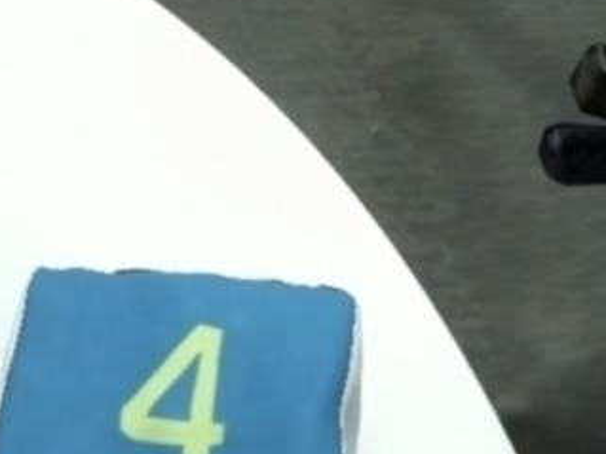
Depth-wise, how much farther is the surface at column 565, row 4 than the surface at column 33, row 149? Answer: 115 centimeters
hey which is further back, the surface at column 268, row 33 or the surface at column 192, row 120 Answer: the surface at column 268, row 33
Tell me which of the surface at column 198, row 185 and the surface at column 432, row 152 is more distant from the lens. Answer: the surface at column 432, row 152
